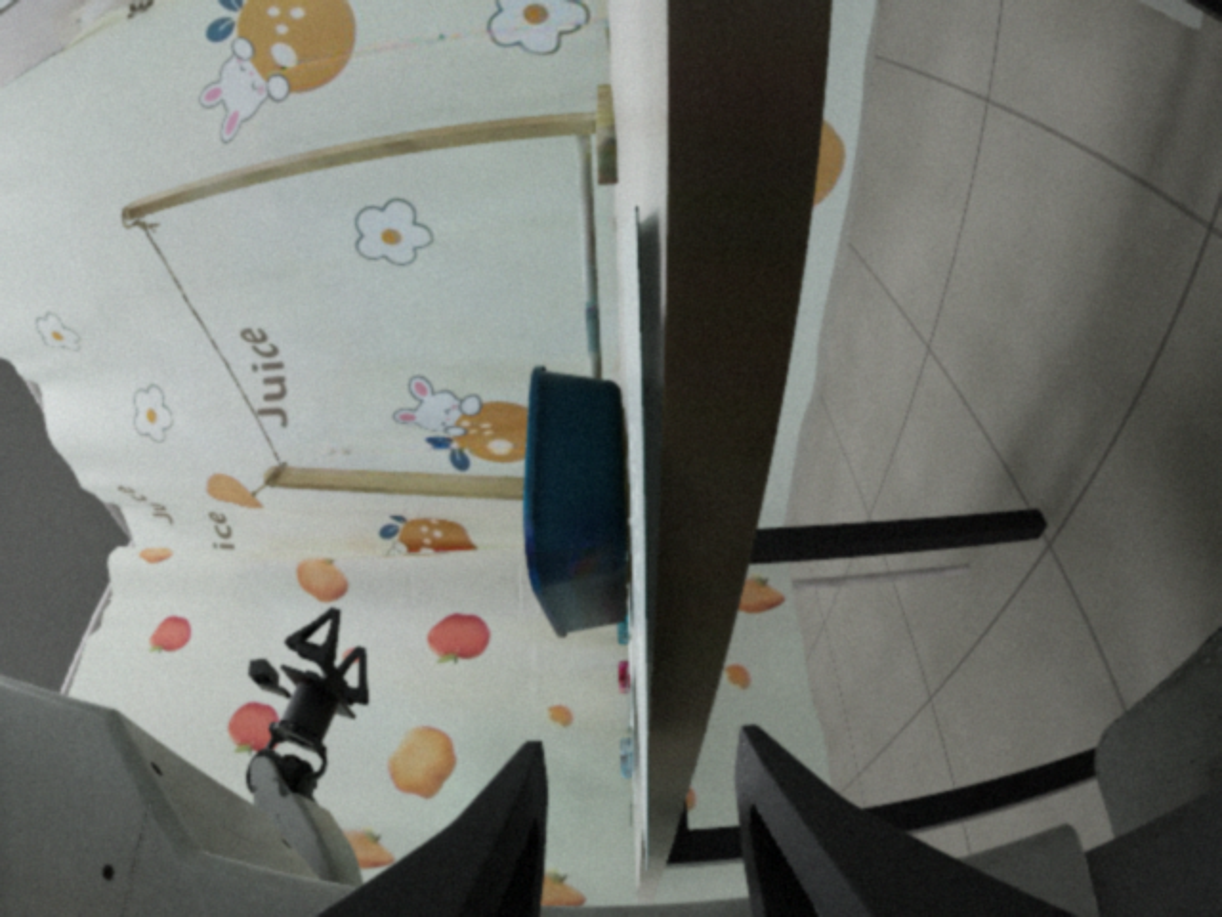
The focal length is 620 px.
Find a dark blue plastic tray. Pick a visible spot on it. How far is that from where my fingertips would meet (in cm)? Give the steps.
Where the fingertips would meet: pixel (640, 760), depth ≈ 10.3 cm
Dark blue plastic tray: pixel (566, 554), depth ≈ 37.3 cm
Forward = object depth - fingertip depth = 37.3 - 10.3 = 27.0 cm
Right of the fingertips ≈ -3.3 cm
Down from the fingertips ≈ 0.4 cm
Total distance = √(forward² + right² + down²) = √(27.0² + (-3.3)² + 0.4²) = 27.2 cm
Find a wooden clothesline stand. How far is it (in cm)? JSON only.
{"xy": [606, 149], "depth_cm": 34.5}
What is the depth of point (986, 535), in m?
0.889
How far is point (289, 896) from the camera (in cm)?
17.3
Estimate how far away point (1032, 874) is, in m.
0.171
